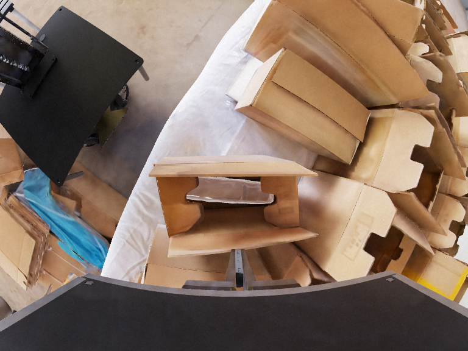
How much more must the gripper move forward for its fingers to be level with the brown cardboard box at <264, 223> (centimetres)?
10.6 cm
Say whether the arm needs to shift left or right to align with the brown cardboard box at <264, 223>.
right
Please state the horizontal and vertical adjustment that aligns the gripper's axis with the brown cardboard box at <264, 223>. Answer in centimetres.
right: 4.0 cm / up: 1.1 cm
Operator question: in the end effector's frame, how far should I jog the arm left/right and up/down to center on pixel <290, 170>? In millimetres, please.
right: 58 mm / up: 82 mm
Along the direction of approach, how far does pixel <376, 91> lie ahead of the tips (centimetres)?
4.5 cm
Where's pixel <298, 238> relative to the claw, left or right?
right
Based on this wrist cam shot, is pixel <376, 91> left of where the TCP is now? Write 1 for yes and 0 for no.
0
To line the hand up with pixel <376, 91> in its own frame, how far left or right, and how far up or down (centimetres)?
right: 20.6 cm / up: 20.0 cm
